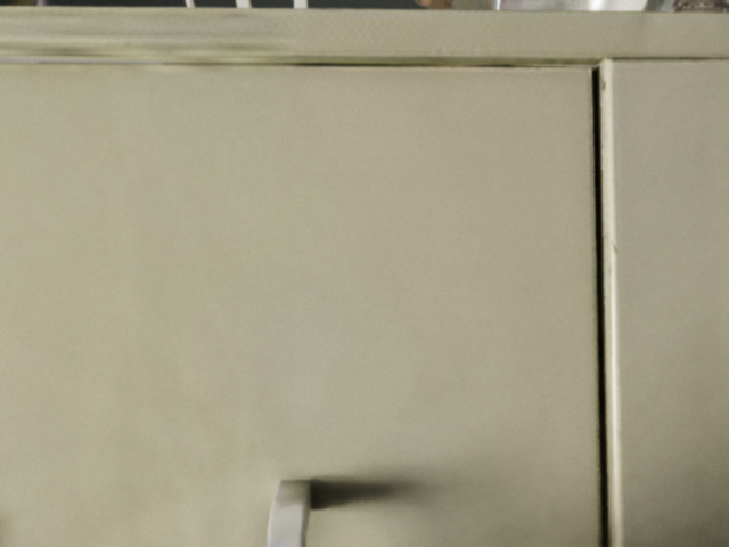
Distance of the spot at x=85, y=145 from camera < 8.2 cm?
No
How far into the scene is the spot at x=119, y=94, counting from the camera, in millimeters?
173 mm
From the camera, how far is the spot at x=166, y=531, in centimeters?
16.9 cm
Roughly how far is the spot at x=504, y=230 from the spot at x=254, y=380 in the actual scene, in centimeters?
8.8 cm
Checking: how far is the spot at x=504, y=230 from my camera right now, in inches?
6.9 in
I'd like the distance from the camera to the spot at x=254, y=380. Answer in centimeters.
17.2 cm
